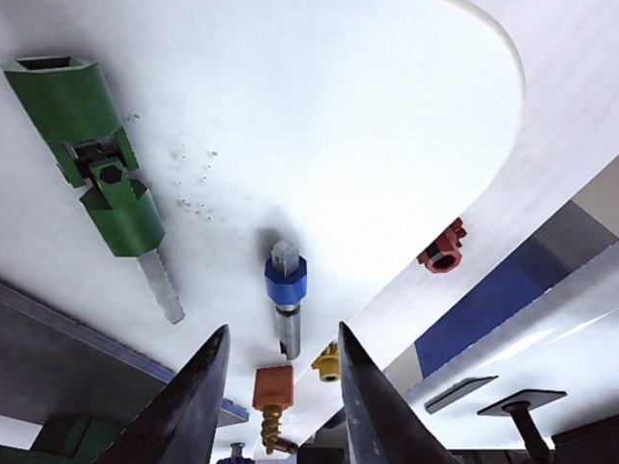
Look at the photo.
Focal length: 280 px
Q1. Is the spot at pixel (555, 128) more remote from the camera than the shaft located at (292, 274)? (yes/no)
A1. yes

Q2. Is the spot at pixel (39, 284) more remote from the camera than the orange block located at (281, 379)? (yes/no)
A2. no

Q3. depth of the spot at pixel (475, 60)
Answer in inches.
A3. 3.4 inches

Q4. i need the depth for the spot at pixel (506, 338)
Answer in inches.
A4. 12.1 inches

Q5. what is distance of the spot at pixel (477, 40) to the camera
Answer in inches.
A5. 3.2 inches

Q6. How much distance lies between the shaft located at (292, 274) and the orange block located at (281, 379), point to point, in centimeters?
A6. 13.4 centimeters

